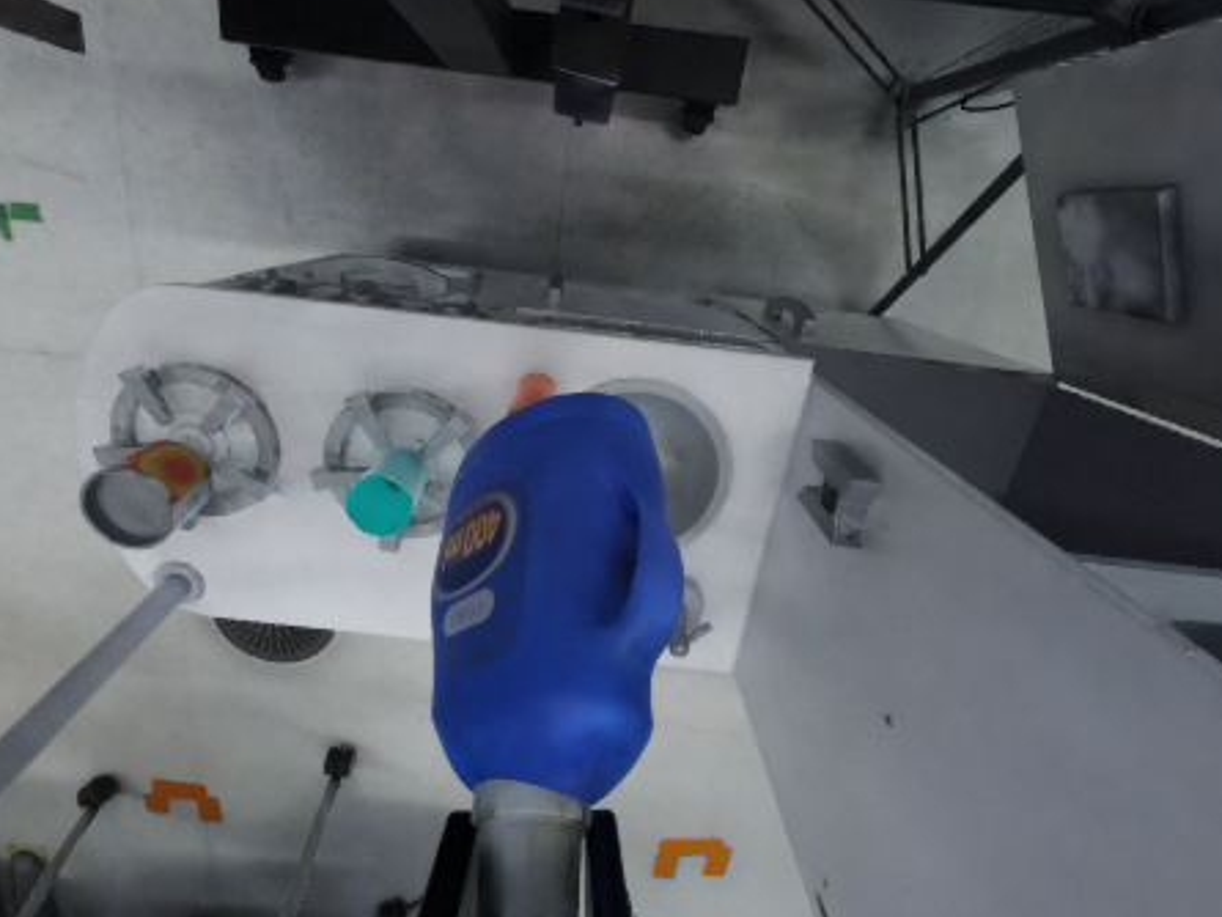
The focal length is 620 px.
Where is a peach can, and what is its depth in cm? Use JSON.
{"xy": [193, 492], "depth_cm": 46.5}
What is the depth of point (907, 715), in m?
0.312
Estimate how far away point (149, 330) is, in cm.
47.4
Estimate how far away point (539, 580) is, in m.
0.141
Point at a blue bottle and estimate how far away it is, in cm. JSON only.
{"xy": [561, 695], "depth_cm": 12.4}
